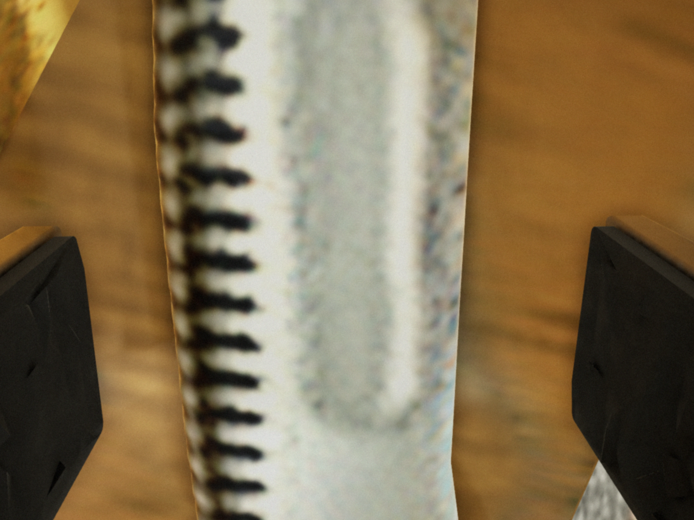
Input: depth from camera for the point at (690,312)
Output: That's 54 mm.
Input: How far does the camera sit from the point at (263,174)?
Output: 75 mm, roughly.
Input: Quick one: depth of the point at (77,248)?
Output: Its depth is about 73 mm.
Input: What's the z-distance of the point at (334,353) from the camera?
Output: Somewhere near 83 mm.
Input: In the actual world, the point at (196,264) is how far from the point at (263,174)?
Output: Somewhere around 13 mm.
Input: the depth at the point at (196,264)?
Output: 79 mm.
